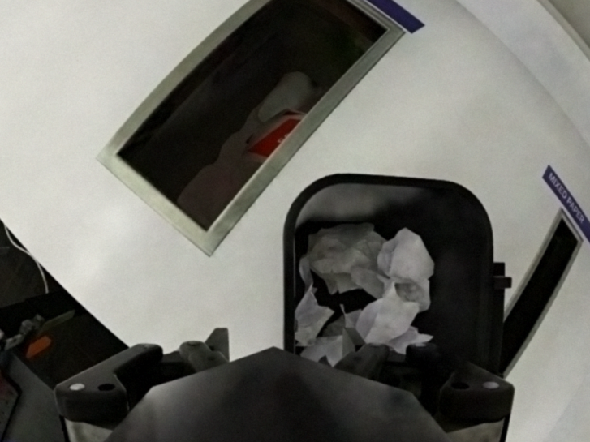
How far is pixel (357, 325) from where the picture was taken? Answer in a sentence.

The depth at pixel (357, 325) is 0.250 metres.

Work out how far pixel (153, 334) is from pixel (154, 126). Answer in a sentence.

From pixel (153, 334) to pixel (154, 126) it is 0.226 metres.

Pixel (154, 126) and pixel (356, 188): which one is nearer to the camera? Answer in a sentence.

Of pixel (154, 126) and pixel (356, 188), the camera is closer to pixel (356, 188).

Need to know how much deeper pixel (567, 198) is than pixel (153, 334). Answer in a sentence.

The distance from the camera to pixel (567, 198) exceeds that to pixel (153, 334) by 0.063 metres.

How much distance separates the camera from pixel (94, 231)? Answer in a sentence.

In this image, the depth of pixel (94, 231) is roughly 0.325 metres.

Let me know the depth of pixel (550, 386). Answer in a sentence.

The z-distance from the camera to pixel (550, 386) is 0.372 metres.

